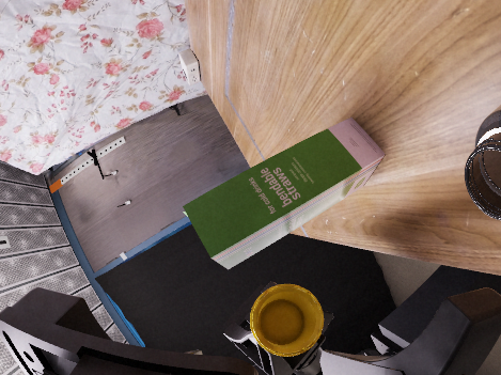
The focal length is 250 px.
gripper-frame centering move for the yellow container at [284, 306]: Right by 2.1 cm; down by 1.4 cm
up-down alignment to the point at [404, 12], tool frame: Up by 22.8 cm
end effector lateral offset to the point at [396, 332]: Right by 28.9 cm
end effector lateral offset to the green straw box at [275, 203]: Right by 1.3 cm
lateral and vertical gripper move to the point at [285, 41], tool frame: Right by 3.2 cm; up by 26.0 cm
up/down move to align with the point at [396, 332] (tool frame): Down by 24.7 cm
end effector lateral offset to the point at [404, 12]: Right by 10.2 cm
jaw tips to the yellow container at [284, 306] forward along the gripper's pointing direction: 7.2 cm
